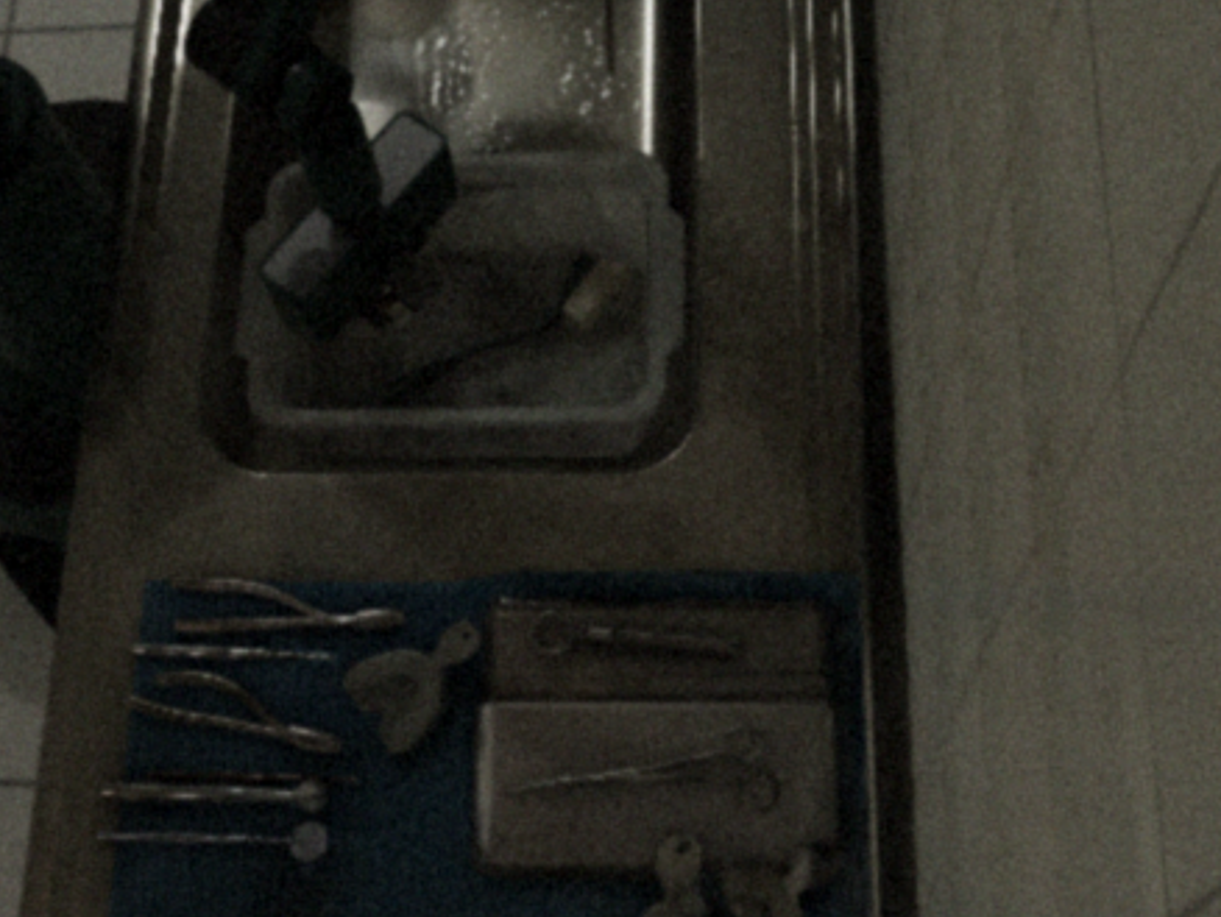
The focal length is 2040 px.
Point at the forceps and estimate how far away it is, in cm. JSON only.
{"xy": [369, 620], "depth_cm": 130.6}
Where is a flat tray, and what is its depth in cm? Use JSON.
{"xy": [776, 631], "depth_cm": 124.8}
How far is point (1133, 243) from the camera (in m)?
0.563
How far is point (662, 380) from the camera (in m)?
1.367
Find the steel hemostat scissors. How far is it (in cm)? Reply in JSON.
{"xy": [597, 779], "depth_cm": 122.7}
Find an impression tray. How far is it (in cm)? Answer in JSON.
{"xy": [681, 865], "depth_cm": 119.1}
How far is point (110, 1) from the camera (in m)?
2.688
